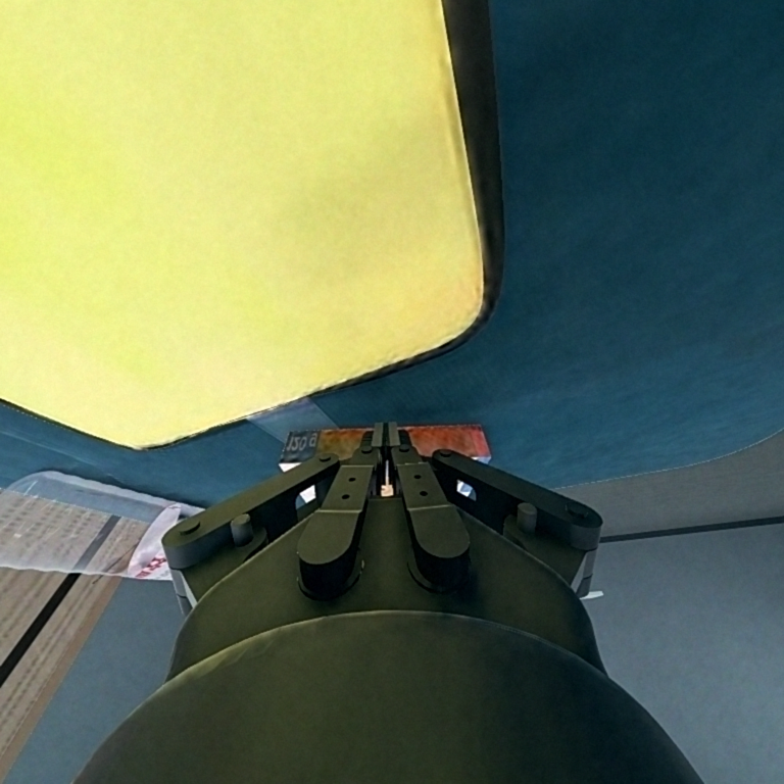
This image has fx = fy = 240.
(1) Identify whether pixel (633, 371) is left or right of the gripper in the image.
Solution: Right
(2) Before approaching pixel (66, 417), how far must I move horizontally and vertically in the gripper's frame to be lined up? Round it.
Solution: 21 centimetres to the left; 1 centimetre up
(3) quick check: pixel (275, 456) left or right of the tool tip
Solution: Left
